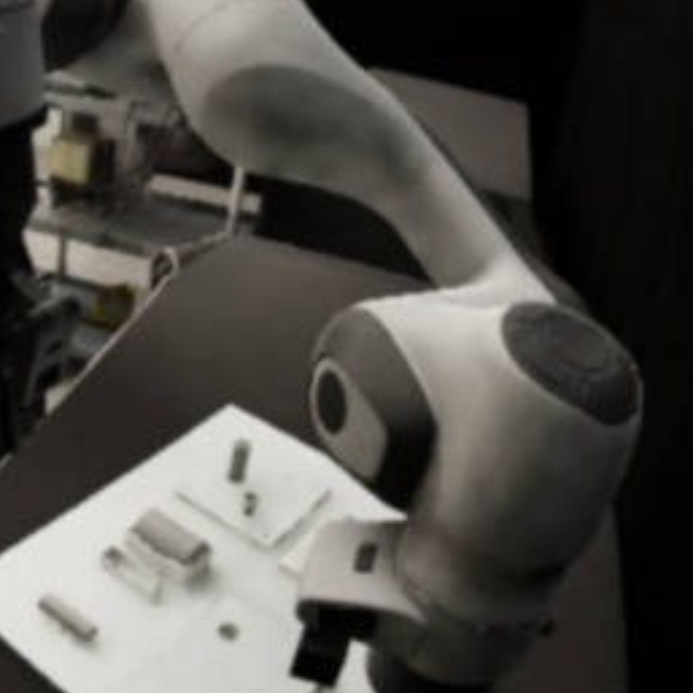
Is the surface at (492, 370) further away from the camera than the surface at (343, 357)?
No
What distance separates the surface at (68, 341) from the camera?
13.1in
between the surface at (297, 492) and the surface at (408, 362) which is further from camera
The surface at (297, 492)
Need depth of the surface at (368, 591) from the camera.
15.2in
